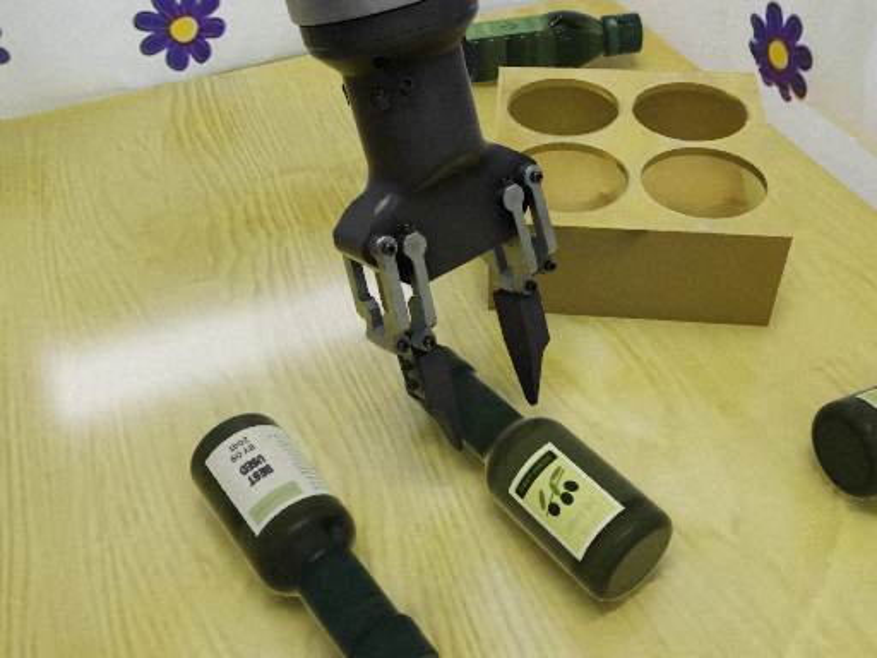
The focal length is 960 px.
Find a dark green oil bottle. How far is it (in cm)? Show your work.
Position in the image: (590, 502)
Edge pixels: (501, 507), (573, 433)
Size in the image = √((573 − 501)² + (507 − 433)²) = 103 px
Actual size ≈ 4.6 cm
Distance from the camera = focal length × actual size / size in the image = 960 × 4.6 / 103 = 42.9 cm
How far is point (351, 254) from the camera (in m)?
0.387
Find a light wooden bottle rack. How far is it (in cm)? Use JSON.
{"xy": [656, 139], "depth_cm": 56.3}
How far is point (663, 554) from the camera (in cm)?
41.5
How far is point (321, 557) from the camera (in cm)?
39.0
